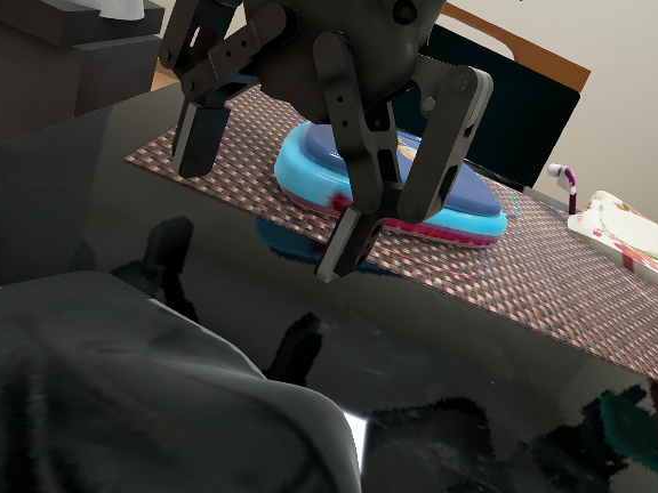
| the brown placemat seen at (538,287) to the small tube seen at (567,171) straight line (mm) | 239 |
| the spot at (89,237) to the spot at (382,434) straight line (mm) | 141 |
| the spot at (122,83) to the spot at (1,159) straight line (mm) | 283 |
